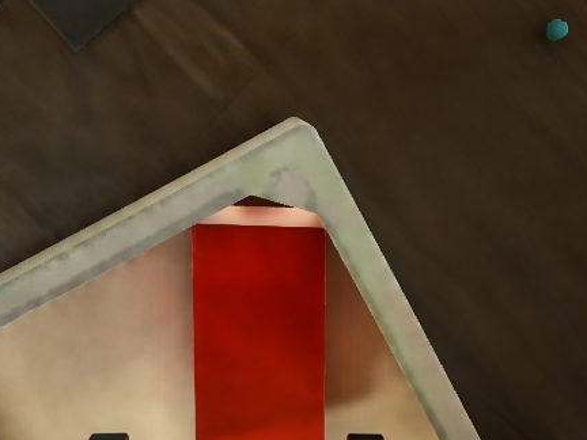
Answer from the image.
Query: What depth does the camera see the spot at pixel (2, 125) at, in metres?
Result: 0.181 m.
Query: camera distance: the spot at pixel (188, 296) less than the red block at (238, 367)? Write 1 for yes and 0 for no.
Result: 0
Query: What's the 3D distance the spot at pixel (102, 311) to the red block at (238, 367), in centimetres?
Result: 4.7 cm.
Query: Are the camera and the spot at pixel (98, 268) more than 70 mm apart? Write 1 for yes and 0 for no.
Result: 1
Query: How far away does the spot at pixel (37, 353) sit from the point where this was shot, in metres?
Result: 0.185 m.
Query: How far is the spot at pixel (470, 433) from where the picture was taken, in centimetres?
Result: 13.4 cm.
